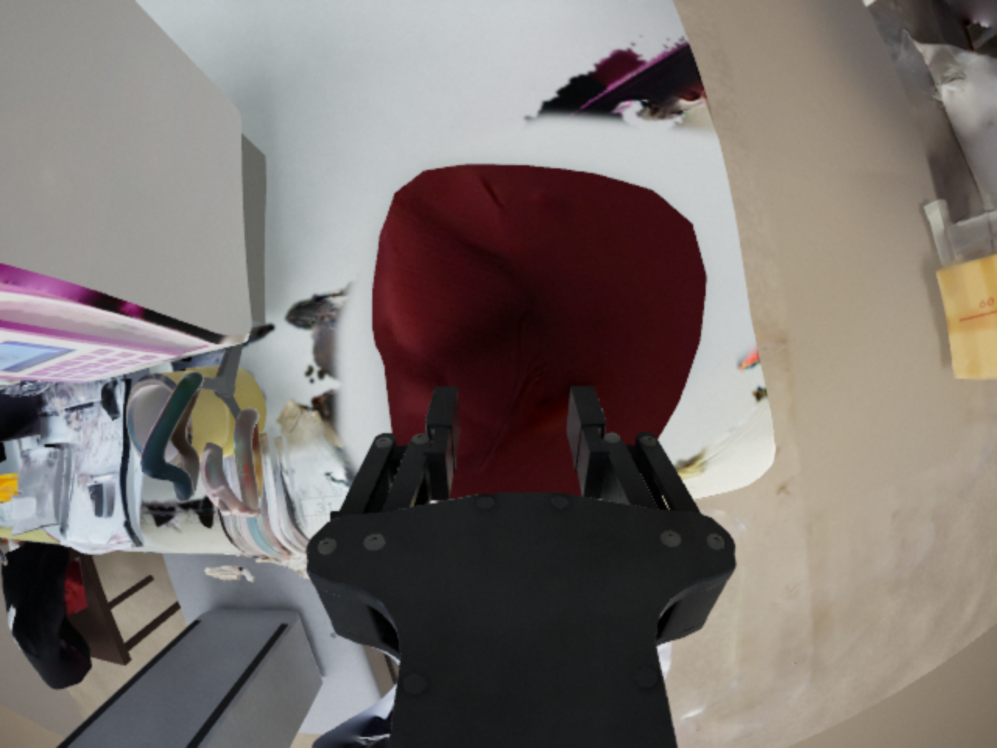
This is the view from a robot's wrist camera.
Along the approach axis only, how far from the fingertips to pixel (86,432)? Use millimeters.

61 mm.

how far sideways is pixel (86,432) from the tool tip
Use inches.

11.1 in to the left.

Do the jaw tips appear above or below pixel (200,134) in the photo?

Below.

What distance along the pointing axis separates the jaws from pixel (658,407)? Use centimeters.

9.0 cm.

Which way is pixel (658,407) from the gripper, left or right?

Right.

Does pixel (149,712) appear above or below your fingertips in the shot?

Below.

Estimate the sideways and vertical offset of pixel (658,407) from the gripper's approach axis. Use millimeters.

84 mm to the right and 57 mm down.

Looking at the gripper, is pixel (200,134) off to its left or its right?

Left.

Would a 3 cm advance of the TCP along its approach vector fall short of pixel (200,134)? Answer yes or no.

Yes.

